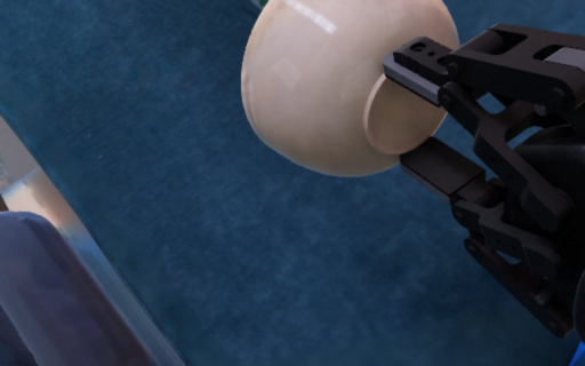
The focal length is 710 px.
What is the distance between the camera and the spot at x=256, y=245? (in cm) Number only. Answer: 53.6
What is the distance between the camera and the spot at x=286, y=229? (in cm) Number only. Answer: 54.1
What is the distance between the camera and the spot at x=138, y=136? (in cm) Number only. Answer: 59.1
